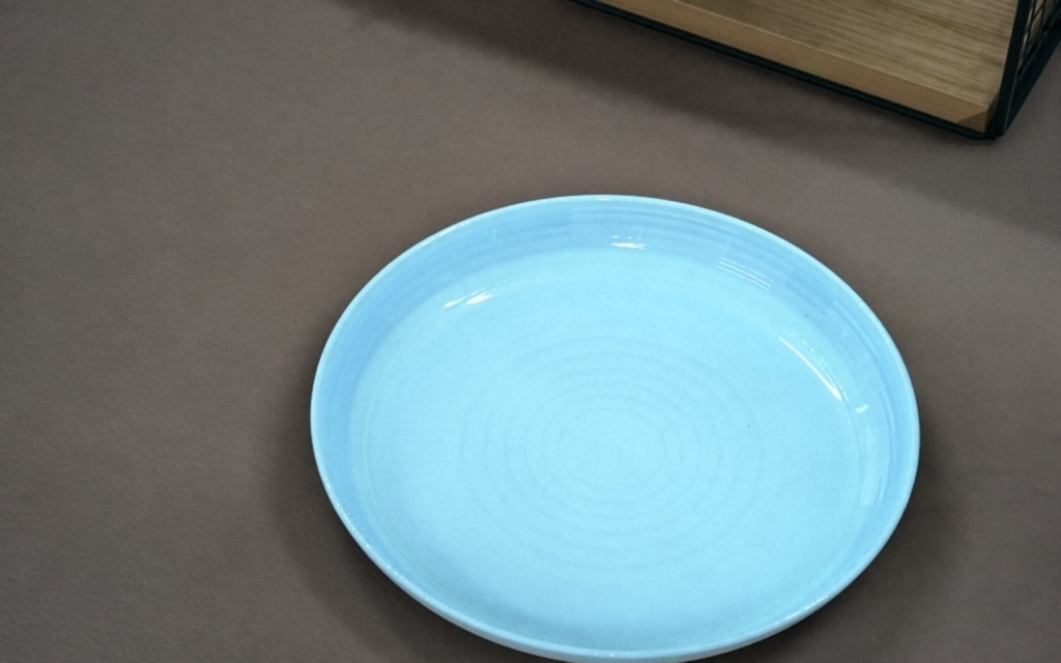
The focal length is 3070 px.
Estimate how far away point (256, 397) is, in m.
0.966
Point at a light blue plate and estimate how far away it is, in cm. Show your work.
Pixel: (540, 396)
Edges: (310, 428), (919, 428)
Span in pixels = 919 − 310 = 609 px
Physical span ≈ 18.7 cm
Depth = focal length × physical span / span in pixels = 3070 × 18.7 / 609 = 94.3 cm
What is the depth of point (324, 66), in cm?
106.9
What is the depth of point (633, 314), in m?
0.988
